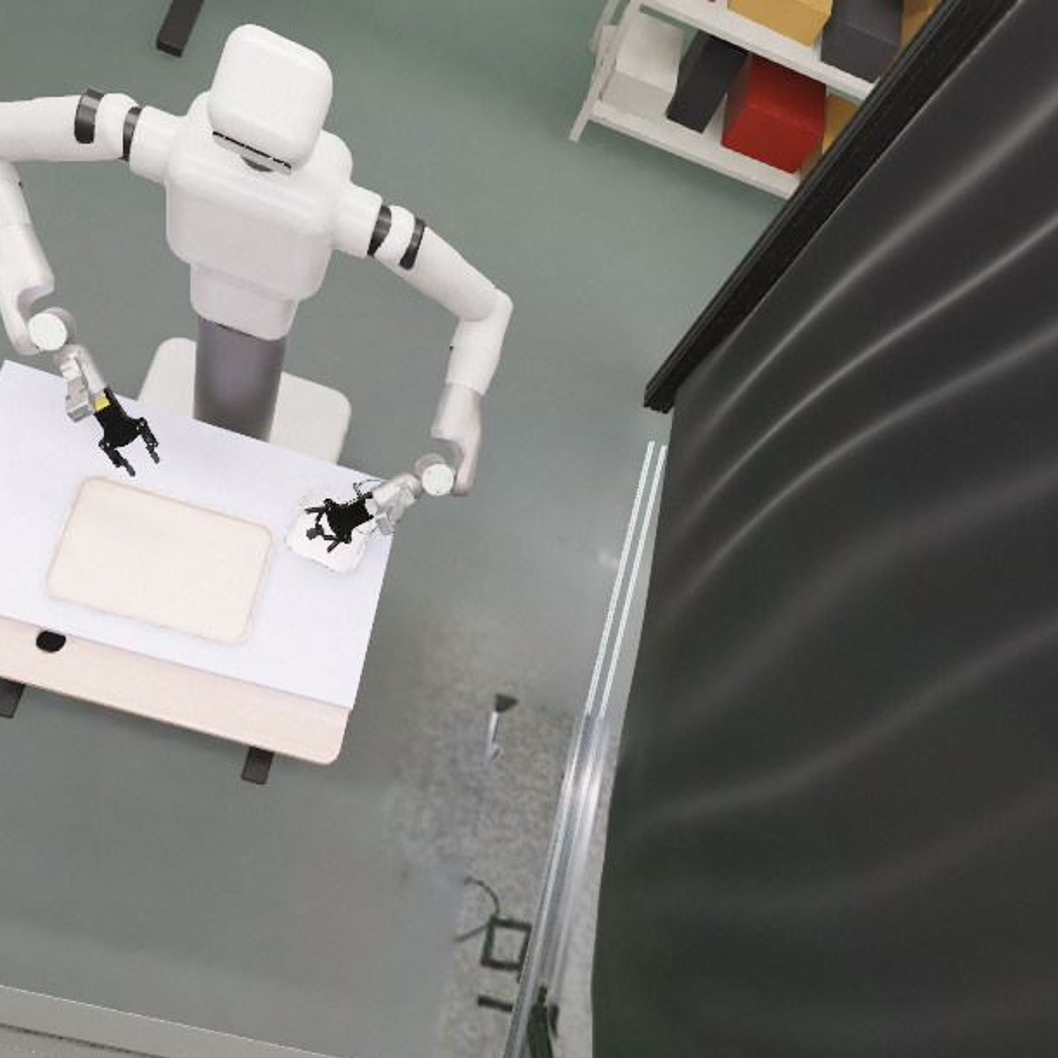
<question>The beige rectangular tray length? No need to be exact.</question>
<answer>Around 38 centimetres, longest side.</answer>
